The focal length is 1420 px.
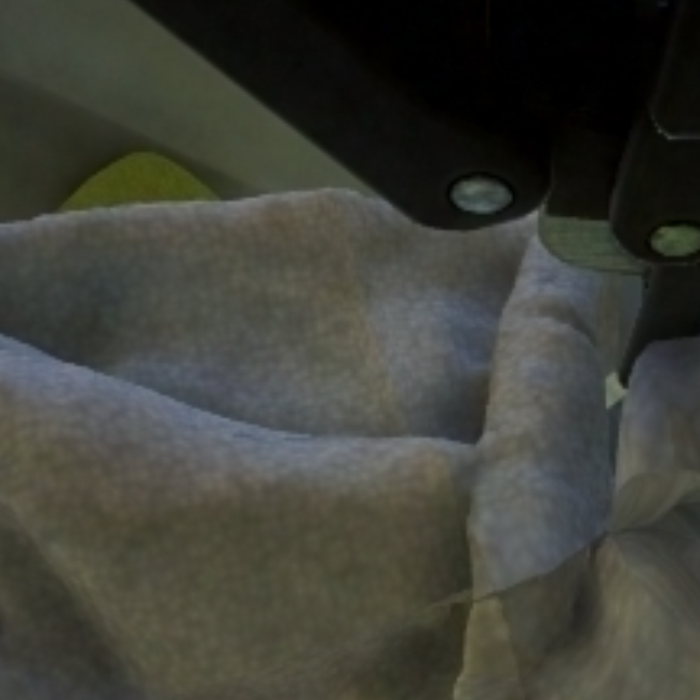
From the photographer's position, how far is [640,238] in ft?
0.41

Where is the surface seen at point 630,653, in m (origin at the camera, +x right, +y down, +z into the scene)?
(0.031, 0.034, 0.154)

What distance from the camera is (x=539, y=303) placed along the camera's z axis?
183 millimetres

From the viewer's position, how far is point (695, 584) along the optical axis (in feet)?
0.49

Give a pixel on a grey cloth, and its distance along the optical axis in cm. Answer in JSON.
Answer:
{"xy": [92, 562], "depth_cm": 15.6}

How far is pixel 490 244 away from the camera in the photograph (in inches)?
7.97

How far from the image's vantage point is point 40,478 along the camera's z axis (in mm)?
156

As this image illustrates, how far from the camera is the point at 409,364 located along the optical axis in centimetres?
18.7

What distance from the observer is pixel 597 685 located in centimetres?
15.7

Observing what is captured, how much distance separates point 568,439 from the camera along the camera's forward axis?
0.551 ft

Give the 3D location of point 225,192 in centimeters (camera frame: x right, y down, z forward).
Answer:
(-4.1, -5.1, 48.6)
